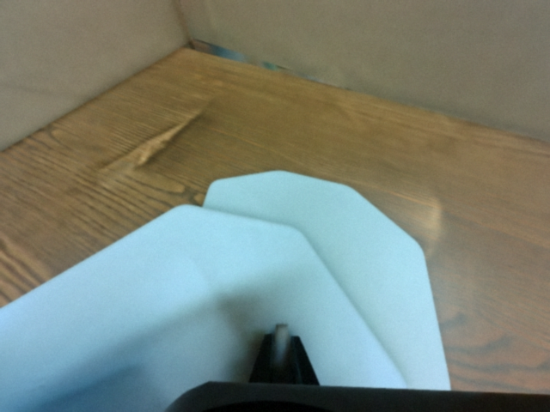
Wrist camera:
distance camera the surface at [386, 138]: 213 millimeters.
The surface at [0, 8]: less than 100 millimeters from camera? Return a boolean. False
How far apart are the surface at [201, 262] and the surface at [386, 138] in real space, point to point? 251 millimeters.
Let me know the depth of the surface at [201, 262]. 125 millimeters.
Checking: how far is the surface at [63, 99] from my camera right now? 228 millimeters.
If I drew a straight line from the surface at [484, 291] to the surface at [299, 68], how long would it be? 342 millimeters.
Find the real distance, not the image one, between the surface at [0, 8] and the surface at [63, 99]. 81 millimeters.
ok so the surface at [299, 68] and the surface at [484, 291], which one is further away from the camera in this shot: The surface at [299, 68].
